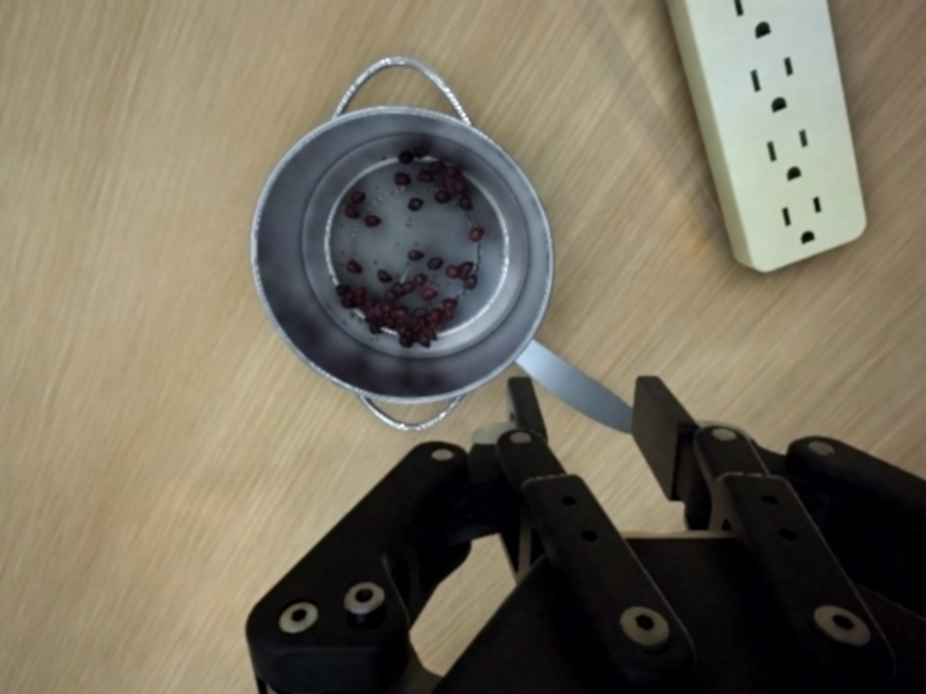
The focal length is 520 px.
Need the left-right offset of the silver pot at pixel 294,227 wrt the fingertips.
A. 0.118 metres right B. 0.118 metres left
B
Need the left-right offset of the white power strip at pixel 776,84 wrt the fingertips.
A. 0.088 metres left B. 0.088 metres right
B
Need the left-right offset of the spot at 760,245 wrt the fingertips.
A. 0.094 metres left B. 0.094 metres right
B
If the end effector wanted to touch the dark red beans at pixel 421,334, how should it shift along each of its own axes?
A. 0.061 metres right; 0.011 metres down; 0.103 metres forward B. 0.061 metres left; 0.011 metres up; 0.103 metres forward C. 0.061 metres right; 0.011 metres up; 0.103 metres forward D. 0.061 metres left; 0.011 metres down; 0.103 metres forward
D
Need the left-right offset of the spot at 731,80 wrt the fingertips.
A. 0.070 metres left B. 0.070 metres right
B
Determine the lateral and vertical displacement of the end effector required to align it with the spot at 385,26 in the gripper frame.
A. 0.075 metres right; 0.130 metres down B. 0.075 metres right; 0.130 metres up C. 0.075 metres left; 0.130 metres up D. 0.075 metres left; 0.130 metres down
C
